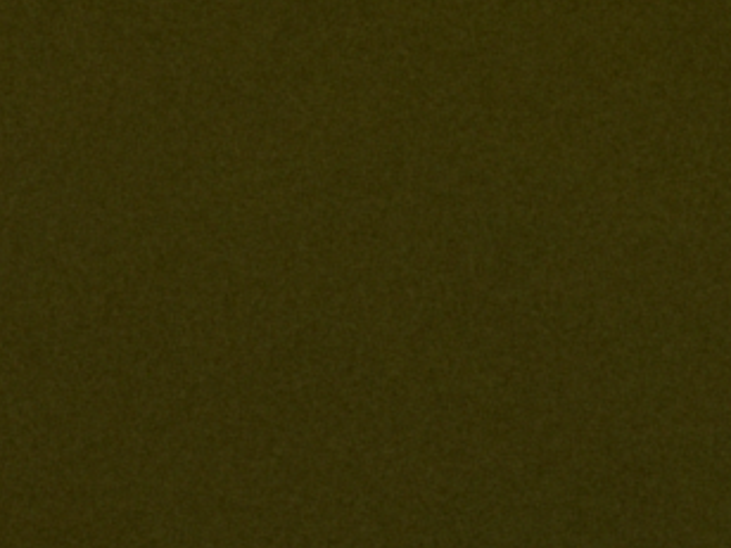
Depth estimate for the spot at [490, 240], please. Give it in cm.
8.4
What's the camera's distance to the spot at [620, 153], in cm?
8.6
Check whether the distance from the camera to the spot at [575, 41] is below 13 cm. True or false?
True
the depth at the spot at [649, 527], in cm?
7.8
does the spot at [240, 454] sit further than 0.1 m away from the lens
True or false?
False
